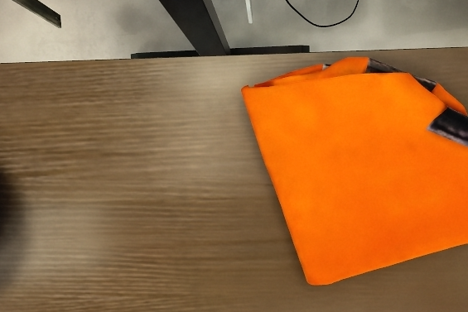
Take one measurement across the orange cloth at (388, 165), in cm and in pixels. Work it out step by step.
Physical size: about 14.4 cm
Endpoints: (357, 57), (415, 257)
Size in the image = sqrt((415 - 357)^2 + (257 - 57)^2) = 208 px
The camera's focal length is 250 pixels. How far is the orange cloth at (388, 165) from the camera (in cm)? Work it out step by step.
Depth = focal length * physical size / size in the image = 250 * 14.4 / 208 = 17.3 cm
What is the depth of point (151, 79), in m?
0.189
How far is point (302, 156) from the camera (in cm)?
17.6
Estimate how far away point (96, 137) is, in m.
0.191
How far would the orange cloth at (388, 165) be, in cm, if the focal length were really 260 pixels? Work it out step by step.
Depth = focal length * physical size / size in the image = 260 * 14.4 / 208 = 18.0 cm
